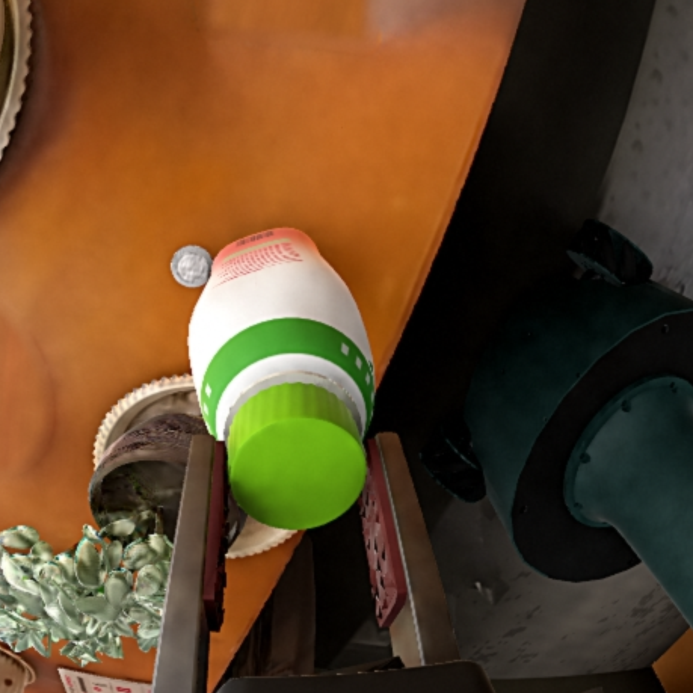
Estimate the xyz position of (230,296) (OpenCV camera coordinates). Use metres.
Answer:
(-0.035, -0.015, 0.150)

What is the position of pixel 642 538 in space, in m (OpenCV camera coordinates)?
(0.360, 0.223, 0.503)

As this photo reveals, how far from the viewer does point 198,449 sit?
10.4cm

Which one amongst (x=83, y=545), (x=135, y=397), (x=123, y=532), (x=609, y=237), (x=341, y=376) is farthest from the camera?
(x=609, y=237)

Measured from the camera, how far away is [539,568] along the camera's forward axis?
2.305 feet

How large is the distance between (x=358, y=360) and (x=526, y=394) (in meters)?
0.565

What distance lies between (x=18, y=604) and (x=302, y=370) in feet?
0.676

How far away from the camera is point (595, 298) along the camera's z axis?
2.144 feet

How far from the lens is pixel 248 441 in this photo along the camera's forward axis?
0.329ft

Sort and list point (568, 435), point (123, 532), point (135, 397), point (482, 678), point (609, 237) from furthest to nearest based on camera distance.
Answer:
point (609, 237)
point (568, 435)
point (135, 397)
point (123, 532)
point (482, 678)

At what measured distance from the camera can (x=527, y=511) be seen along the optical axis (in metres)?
0.644

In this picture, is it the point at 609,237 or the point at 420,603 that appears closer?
the point at 420,603

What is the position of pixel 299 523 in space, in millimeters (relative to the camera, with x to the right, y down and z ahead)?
(-10, 40, 110)

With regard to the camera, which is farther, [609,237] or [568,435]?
[609,237]

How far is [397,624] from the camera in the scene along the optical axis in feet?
0.286

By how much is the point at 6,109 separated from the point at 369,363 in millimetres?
246

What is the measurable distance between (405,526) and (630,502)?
0.575 metres

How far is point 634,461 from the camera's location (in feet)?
1.791

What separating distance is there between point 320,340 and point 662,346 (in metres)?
0.615

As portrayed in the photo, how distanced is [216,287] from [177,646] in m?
0.120

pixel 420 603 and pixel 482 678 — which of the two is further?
pixel 420 603

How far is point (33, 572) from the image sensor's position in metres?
0.199

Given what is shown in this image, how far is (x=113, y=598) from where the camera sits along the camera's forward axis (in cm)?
20.4
